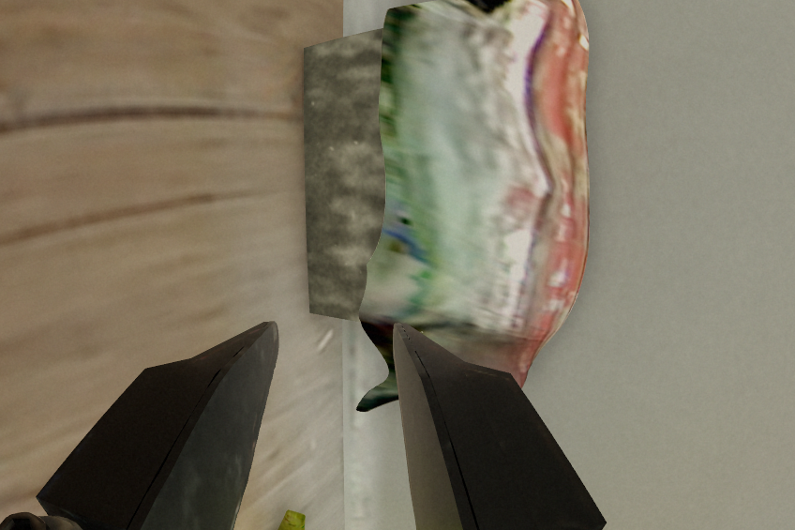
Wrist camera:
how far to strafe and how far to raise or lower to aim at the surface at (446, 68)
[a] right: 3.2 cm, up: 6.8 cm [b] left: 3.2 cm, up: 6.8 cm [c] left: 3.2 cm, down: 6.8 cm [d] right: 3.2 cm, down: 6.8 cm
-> a
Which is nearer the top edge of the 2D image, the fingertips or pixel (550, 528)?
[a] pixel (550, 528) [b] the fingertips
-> b
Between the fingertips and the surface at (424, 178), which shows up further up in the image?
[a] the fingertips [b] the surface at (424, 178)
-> b
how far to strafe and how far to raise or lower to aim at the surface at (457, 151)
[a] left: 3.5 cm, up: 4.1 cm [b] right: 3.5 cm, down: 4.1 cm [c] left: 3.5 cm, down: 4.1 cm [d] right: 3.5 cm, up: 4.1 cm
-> d
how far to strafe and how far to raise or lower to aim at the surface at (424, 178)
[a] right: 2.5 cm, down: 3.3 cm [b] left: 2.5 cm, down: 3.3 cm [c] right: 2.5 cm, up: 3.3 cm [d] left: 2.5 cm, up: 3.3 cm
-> c
